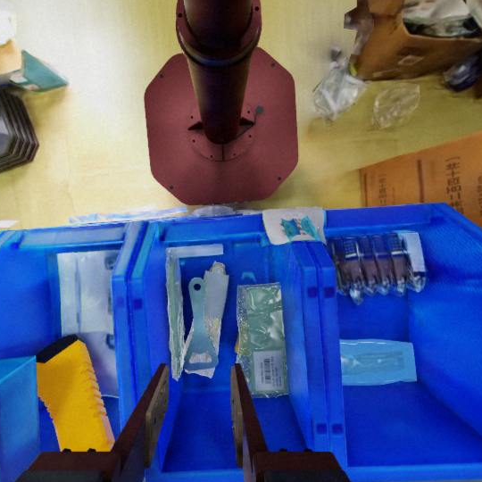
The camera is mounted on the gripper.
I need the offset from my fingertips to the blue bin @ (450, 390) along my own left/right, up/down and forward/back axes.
Right: 19.4 cm, down: 3.1 cm, forward: 4.6 cm
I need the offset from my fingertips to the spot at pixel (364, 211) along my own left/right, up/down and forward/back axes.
Right: 13.2 cm, up: 11.0 cm, forward: 4.3 cm
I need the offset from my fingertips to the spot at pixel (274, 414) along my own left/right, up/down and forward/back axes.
Right: 5.7 cm, down: 5.5 cm, forward: 5.4 cm
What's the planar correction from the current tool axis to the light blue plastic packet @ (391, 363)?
Right: 16.8 cm, down: 2.4 cm
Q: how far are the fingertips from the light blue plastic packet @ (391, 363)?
18.4 cm
